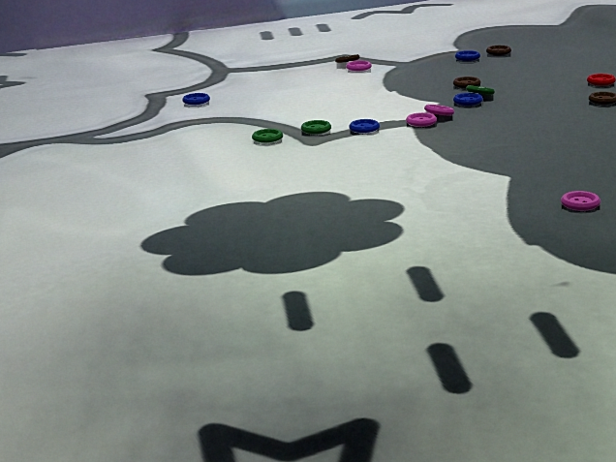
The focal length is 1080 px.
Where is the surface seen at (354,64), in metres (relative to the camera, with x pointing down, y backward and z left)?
(-0.074, -0.480, -0.020)

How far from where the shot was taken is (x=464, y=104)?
41.6cm

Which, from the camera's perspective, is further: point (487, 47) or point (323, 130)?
point (487, 47)

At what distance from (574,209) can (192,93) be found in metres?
0.188

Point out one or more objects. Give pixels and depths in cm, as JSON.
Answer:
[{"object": "blue button", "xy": [354, 125], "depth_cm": 39.3}, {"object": "pink button", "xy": [410, 119], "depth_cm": 39.7}, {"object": "green button", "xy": [310, 128], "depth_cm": 39.3}]

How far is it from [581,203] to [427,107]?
0.104m

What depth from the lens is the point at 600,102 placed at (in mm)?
409

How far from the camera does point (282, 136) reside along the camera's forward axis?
1.276ft

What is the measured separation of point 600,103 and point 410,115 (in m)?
0.073

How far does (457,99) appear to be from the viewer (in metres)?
0.418

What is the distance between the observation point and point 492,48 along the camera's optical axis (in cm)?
49.3

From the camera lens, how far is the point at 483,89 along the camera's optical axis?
422 millimetres

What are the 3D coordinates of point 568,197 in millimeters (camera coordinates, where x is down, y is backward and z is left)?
(-10, -319, -77)

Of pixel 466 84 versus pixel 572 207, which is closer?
pixel 572 207

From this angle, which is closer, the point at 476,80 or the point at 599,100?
the point at 599,100

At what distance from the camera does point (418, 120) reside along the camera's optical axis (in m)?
0.395

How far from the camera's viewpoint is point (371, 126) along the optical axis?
1.283 ft

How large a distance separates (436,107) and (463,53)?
9.6cm
